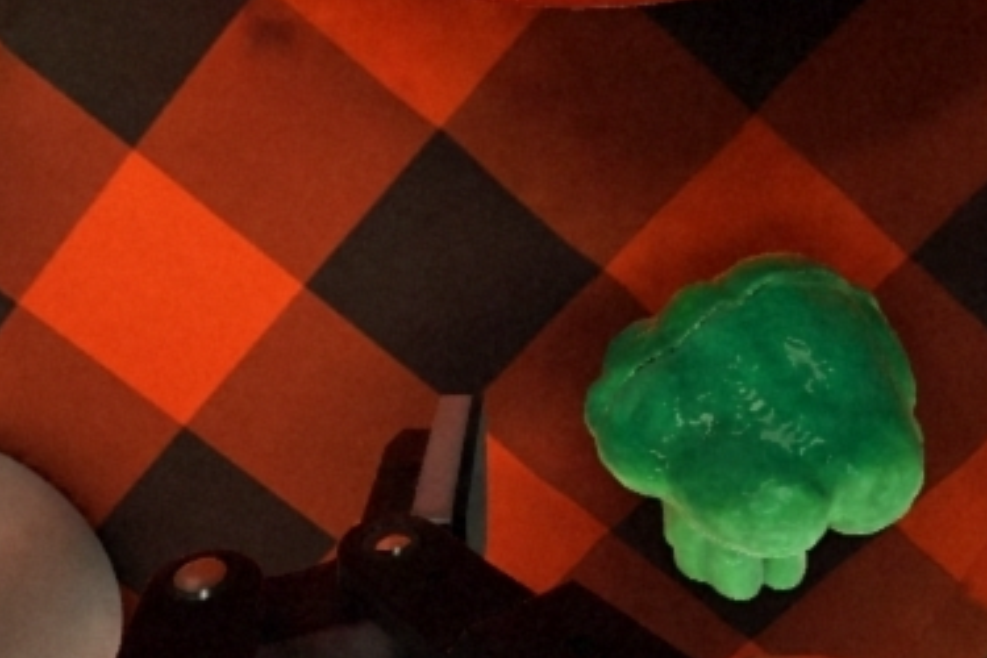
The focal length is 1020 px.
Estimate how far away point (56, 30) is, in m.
0.184
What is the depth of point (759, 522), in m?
0.147
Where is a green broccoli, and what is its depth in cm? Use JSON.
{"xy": [775, 348], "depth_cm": 15.3}
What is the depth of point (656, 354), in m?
0.160
